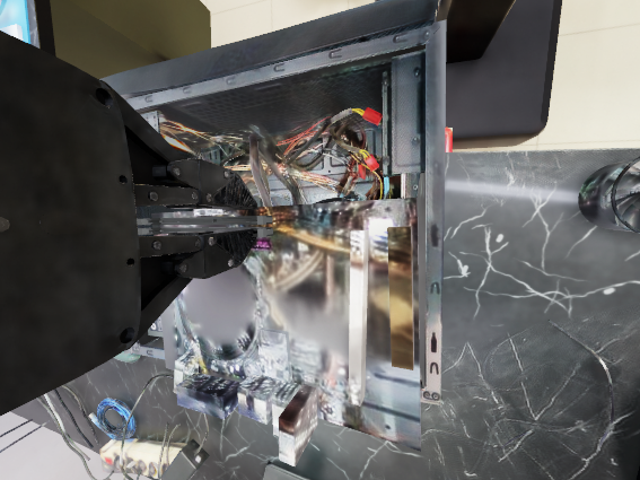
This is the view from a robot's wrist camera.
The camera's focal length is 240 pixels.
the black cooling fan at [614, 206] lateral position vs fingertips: 38 cm right
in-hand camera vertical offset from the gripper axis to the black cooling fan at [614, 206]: 2 cm up
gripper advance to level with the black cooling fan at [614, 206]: 13 cm
